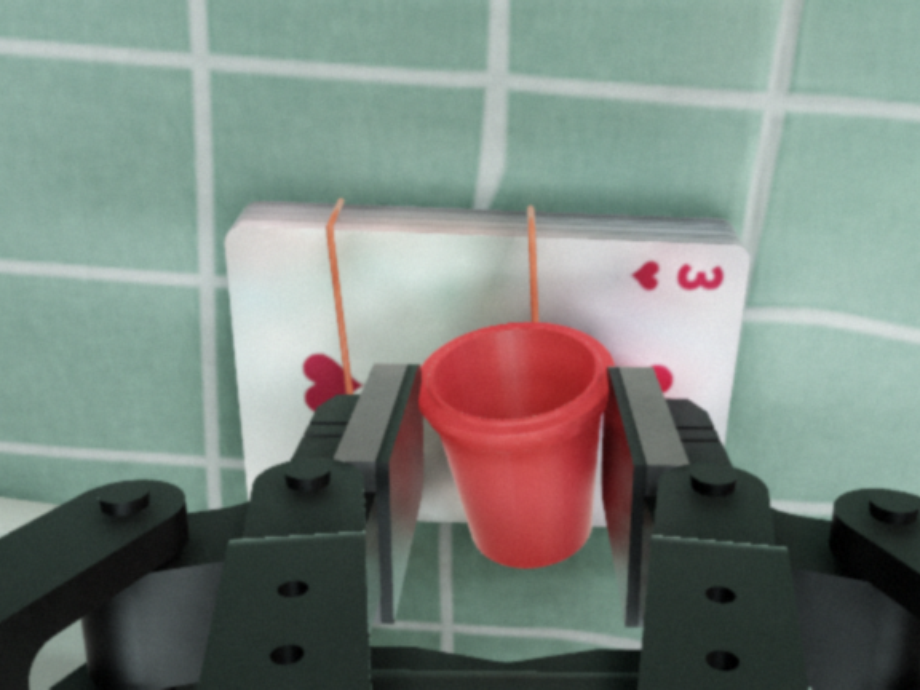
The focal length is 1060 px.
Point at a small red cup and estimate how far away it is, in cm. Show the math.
Pixel: (547, 400)
Edges: (491, 558), (524, 322)
Size in pixels = sqrt((524 - 491)^2 + (558 - 322)^2) = 238 px
True size: about 3.8 cm
Distance from the camera = focal length * true size / size in pixels = 1060 * 3.8 / 238 = 16.9 cm
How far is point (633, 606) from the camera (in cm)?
13.0
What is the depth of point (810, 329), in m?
0.19
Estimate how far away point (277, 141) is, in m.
0.17
